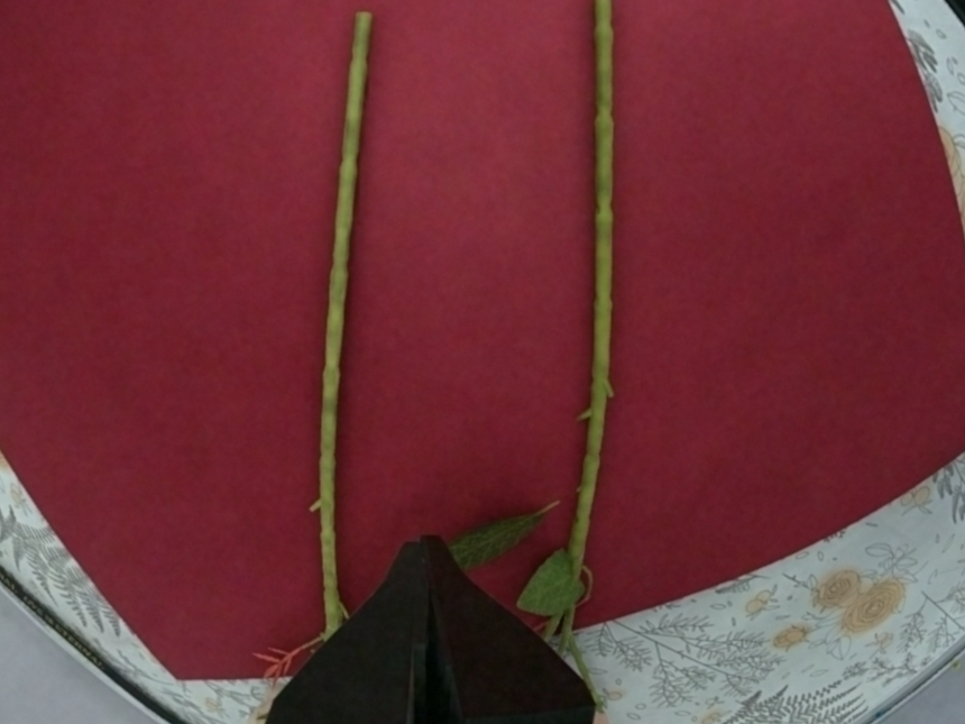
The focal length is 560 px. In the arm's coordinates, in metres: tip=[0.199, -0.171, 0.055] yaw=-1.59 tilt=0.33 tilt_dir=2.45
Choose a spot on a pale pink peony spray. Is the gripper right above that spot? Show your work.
Pale pink peony spray: pixel (555, 578)
Where the gripper would land: (462, 439)
Error right in the picture ≈ 0.047 m
Error up in the picture ≈ -0.063 m
Picture right, in the arm's axes = (cos(yaw), sin(yaw)) = (cos(-1.59), sin(-1.59)) = (-0.019, -1.000)
Picture up, in the arm's axes = (-sin(yaw), cos(yaw)) = (1.000, -0.019)
Move = error right × picture right + error up × picture up = 0.047 × (-0.019, -1.000) + (-0.063) × (1.000, -0.019) = (-0.064, -0.046) m
Goal = tip + move = (0.199, -0.171) + (-0.064, -0.046) = (0.135, -0.217) m
Distance to move = √((-0.064)² + (-0.046)²) = 0.079 m
Lined up (within 0.02 m)? 0.079 ≥ 0.02, so no
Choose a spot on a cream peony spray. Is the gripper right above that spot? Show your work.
Cream peony spray: pixel (337, 286)
Where the gripper would land: (462, 439)
Error right in the picture ≈ -0.048 m
Error up in the picture ≈ 0.065 m
Picture right, in the arm's axes = (cos(yaw), sin(yaw)) = (cos(-1.59), sin(-1.59)) = (-0.019, -1.000)
Picture up, in the arm's axes = (-sin(yaw), cos(yaw)) = (1.000, -0.019)
Move = error right × picture right + error up × picture up = -0.048 × (-0.019, -1.000) + 0.065 × (1.000, -0.019) = (0.066, 0.047) m
Goal = tip + move = (0.199, -0.171) + (0.066, 0.047) = (0.265, -0.124) m
Distance to move = √(0.066² + 0.047²) = 0.081 m
Lined up (within 0.02 m)? 0.081 ≥ 0.02, so no
